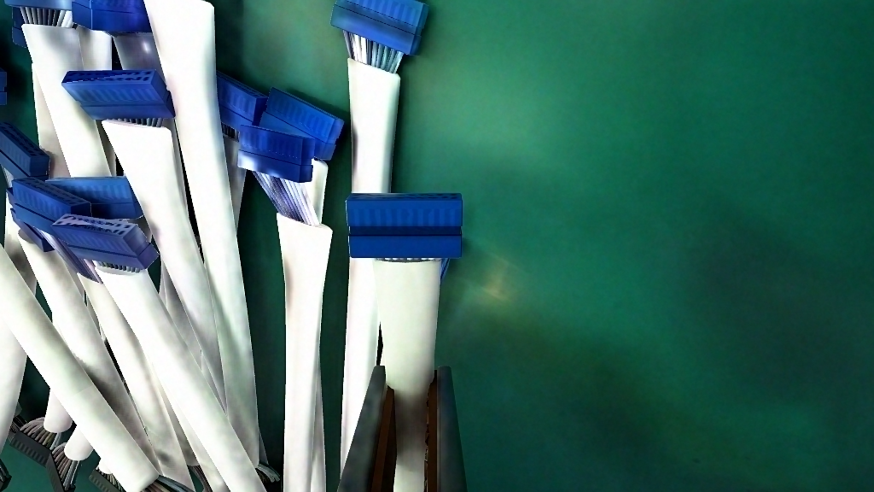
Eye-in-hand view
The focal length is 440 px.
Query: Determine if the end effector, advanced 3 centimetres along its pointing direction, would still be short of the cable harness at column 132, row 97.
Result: yes
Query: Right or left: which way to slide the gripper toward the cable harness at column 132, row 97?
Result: left
